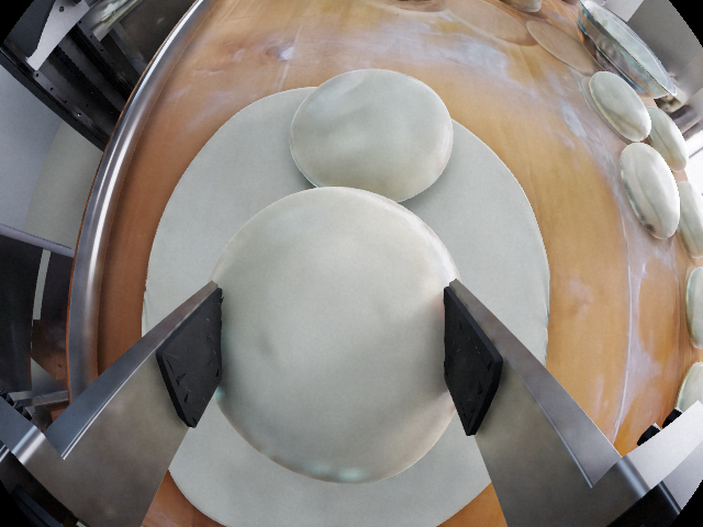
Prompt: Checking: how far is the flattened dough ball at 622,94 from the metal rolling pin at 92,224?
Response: My estimate is 51.7 cm.

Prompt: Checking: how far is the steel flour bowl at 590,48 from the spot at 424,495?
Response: My estimate is 53.7 cm.

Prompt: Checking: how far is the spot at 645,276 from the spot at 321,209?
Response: My estimate is 29.6 cm.

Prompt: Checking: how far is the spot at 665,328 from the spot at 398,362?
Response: My estimate is 31.5 cm.

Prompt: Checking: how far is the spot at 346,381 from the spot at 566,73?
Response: My estimate is 38.1 cm.

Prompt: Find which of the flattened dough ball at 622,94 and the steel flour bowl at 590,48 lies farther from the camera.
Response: The steel flour bowl is farther.

